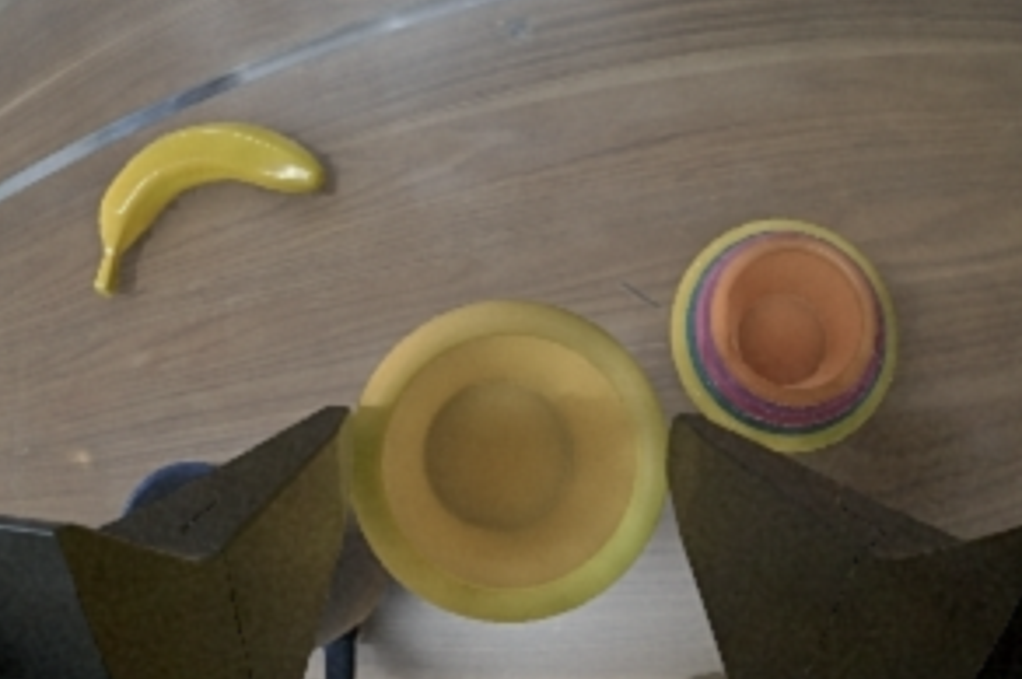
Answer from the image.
Q1. Could you check which is nearer to the camera, the orange stacking cup at (799, 288) or the yellow toy banana at (236, 152)?
Options: the yellow toy banana | the orange stacking cup
A1. the orange stacking cup

Q2. Verify: width of the small yellow stacking cup at (544, 477) > 2 centimeters?
Options: No | Yes
A2. Yes

